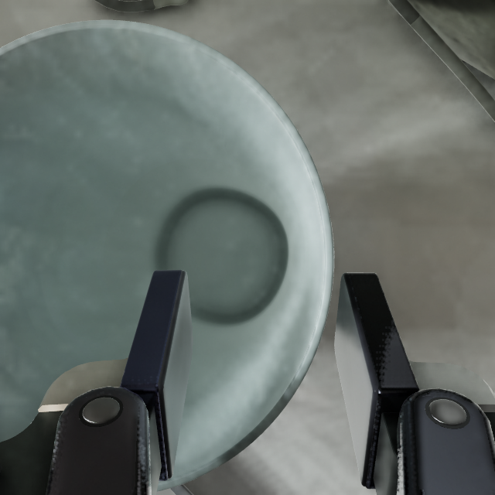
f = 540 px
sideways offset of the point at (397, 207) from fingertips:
right 6.1 cm
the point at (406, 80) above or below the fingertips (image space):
above
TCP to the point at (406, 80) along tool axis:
14.1 cm
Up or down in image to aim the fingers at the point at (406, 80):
up
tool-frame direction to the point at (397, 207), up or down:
down
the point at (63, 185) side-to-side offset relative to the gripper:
left 5.6 cm
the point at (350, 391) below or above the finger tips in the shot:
below
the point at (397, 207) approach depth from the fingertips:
11.5 cm
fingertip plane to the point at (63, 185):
4.5 cm
